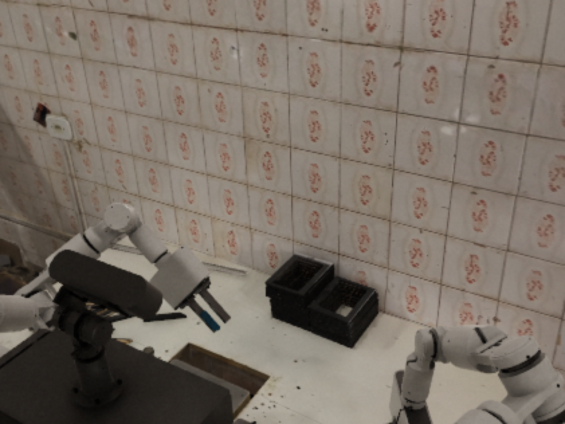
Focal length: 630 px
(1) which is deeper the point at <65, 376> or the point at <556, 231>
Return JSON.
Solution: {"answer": "point at <556, 231>"}
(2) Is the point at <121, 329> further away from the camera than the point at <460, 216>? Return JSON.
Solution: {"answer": true}
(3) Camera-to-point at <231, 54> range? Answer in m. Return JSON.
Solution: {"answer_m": 1.69}
